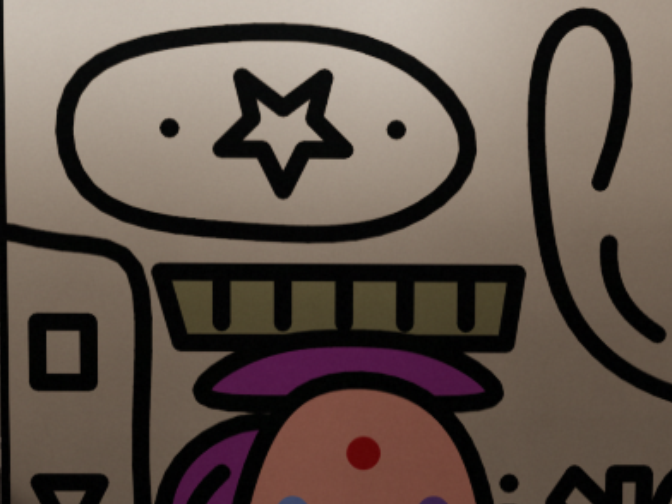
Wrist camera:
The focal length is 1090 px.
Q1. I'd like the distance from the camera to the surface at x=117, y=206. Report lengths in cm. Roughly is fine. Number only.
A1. 11

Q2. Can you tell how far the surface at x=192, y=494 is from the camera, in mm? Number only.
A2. 110

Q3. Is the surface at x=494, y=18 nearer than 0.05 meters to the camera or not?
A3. no

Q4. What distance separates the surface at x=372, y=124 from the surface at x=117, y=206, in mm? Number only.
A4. 26

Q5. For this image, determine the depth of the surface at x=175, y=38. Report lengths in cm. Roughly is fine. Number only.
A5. 11

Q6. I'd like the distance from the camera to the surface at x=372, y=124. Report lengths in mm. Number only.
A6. 105

